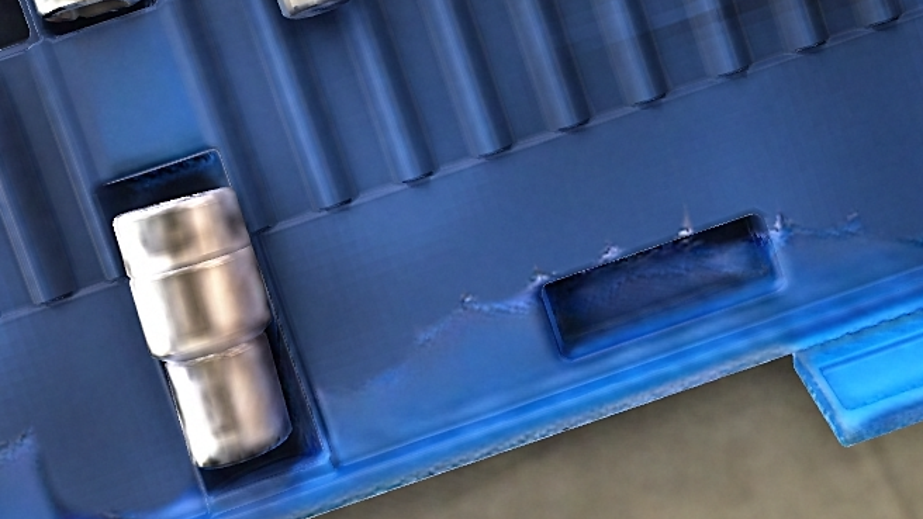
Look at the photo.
Question: The chrome socket adapter at 208,245 length? I need it in cm.
Answer: About 3.9 centimeters, I think.

Question: What's the camera's distance to the chrome socket adapter at 208,245? I need it in cm.
Answer: 14.2 centimeters, roughly.

